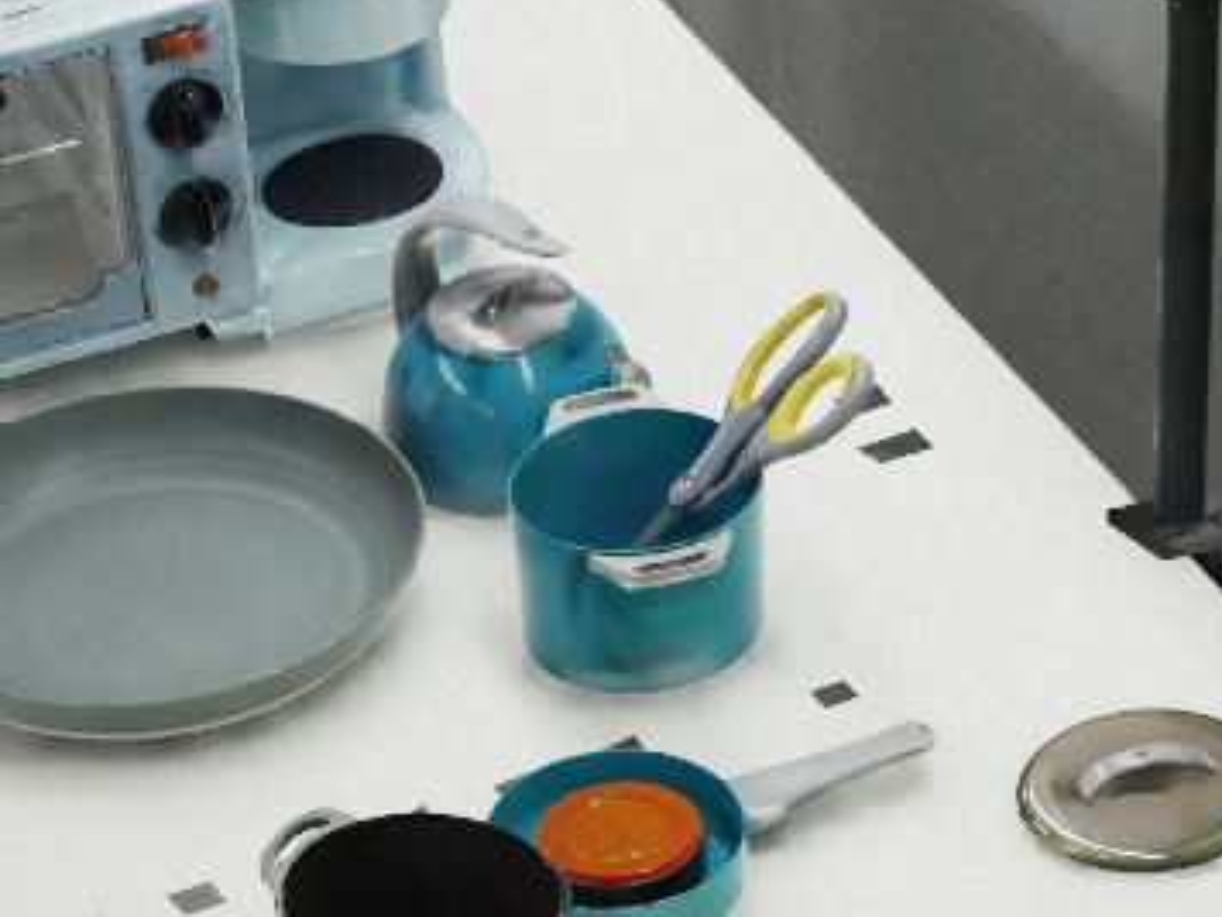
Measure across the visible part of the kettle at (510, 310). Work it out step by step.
Actual size ≈ 6.9 cm
Endpoints: (425, 310), (575, 310)
Apparent size = 575 - 425 = 150 px
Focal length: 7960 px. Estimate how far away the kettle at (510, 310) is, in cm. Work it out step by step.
Distance from the camera = focal length × actual size / apparent size = 7960 × 6.9 / 150 = 366.2 cm
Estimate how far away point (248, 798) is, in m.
3.441
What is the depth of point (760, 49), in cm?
475.7
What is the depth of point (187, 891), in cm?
338.6
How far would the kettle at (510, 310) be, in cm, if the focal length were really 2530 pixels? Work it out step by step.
Distance from the camera = focal length × actual size / apparent size = 2530 × 6.9 / 150 = 116.4 cm
